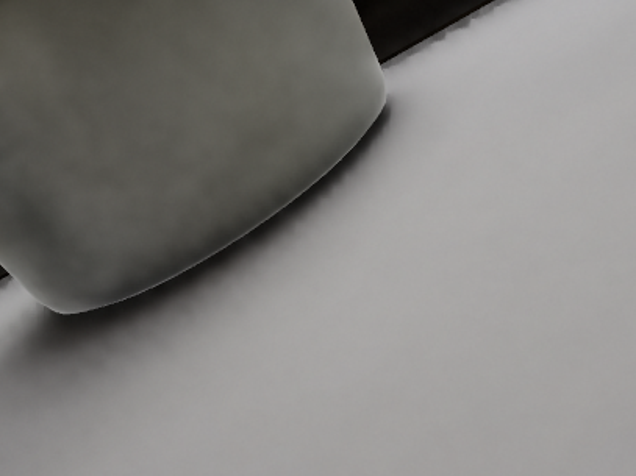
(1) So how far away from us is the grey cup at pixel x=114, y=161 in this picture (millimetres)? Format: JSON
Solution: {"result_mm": 187}
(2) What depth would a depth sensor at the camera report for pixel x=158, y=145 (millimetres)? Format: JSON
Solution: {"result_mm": 187}
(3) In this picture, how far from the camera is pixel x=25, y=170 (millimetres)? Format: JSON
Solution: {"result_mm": 191}
